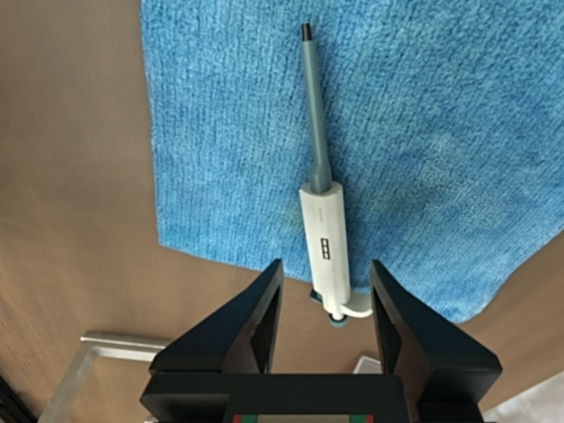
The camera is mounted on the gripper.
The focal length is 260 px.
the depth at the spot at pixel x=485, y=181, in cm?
About 15.9 cm.
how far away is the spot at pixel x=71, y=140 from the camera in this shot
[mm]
About 215 mm.
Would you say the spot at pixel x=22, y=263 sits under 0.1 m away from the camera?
Nope.
